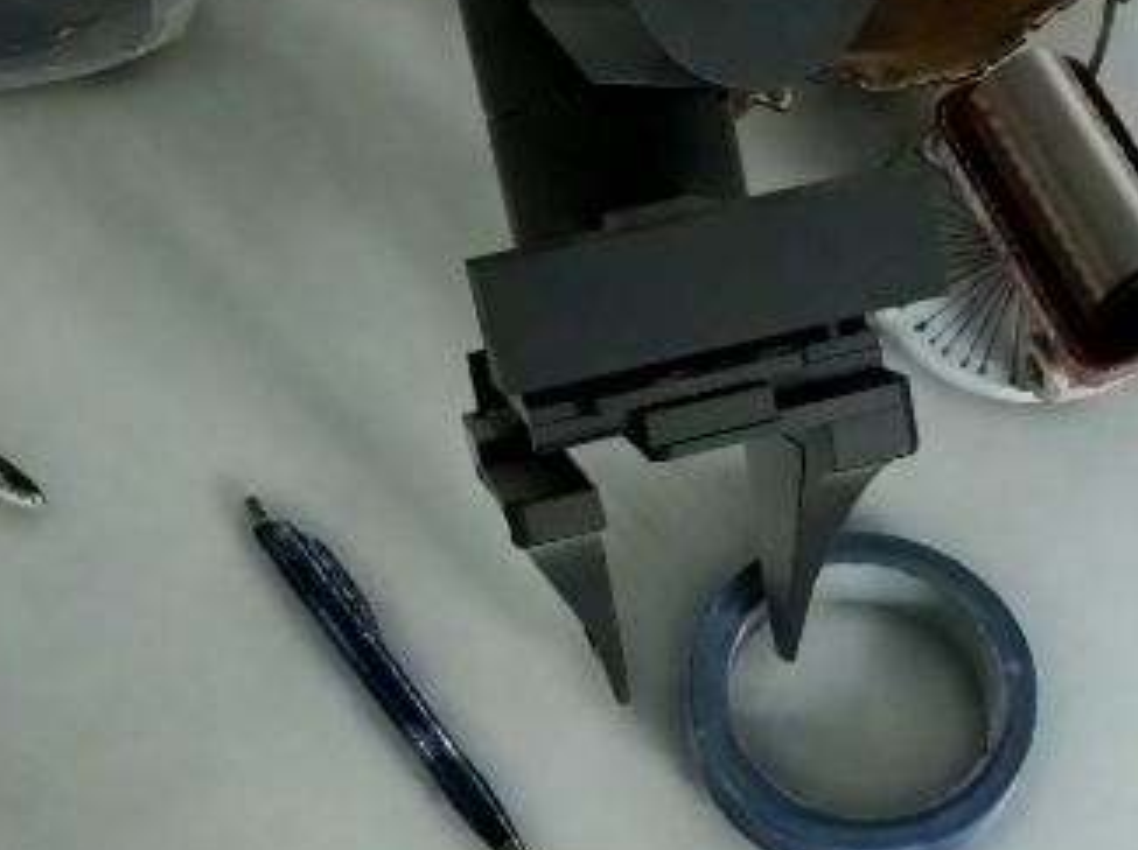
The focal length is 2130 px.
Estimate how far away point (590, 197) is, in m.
0.472
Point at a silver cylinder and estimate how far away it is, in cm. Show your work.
Pixel: (1125, 222)
Endpoints: (1030, 222), (1130, 165)
Size in pixels = sqrt((1130 - 1030)^2 + (222 - 165)^2) = 115 px
Physical size: about 3.2 cm
Distance = focal length * physical size / size in pixels = 2130 * 3.2 / 115 = 59.3 cm
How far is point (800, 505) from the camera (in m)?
0.516
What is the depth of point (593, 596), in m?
0.521
